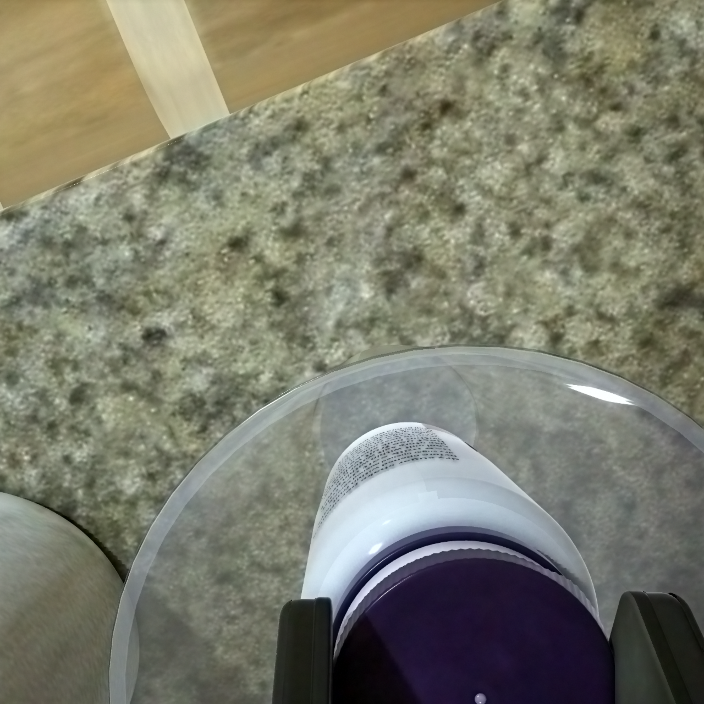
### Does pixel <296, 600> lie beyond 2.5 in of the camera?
yes

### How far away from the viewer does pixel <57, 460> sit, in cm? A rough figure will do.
30

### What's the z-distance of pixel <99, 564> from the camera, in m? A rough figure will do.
0.30

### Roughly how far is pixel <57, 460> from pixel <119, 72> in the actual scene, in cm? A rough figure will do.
20

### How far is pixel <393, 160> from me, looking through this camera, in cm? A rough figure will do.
29

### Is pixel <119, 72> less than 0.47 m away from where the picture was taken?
yes

